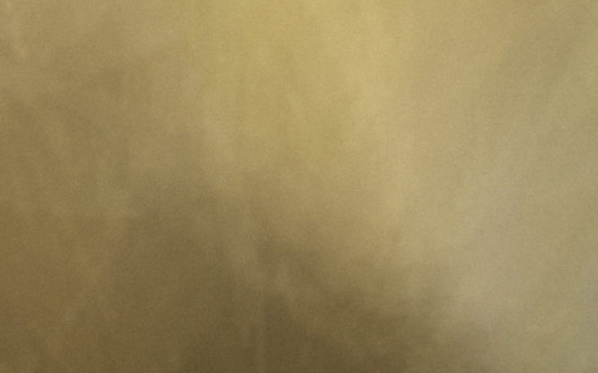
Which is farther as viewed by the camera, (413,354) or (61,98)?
(413,354)

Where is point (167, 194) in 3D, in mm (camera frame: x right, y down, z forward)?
(-15, 1, 107)

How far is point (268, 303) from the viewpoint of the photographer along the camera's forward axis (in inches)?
4.89

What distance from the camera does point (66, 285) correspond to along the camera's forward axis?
107 mm

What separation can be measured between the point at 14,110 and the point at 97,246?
2.4cm

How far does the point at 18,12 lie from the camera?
8.1 centimetres

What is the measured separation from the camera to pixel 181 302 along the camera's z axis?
121mm

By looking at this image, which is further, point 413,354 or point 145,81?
point 413,354

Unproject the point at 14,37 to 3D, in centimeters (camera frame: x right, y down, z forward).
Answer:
(-2.5, -1.3, 8.3)

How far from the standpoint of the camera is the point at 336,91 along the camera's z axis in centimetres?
10.0

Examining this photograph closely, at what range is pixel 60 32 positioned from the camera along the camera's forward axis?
0.086 m

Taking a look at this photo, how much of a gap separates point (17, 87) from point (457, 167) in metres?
0.046

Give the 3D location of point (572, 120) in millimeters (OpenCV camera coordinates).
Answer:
(26, -6, 90)

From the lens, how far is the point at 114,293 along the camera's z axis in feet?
0.372

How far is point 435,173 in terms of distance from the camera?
0.103 metres

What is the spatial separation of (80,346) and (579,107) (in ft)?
0.214

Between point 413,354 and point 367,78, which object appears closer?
point 367,78

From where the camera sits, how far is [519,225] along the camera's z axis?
10.0 cm

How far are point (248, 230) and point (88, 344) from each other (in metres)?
0.025

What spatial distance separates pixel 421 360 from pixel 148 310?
3.6cm
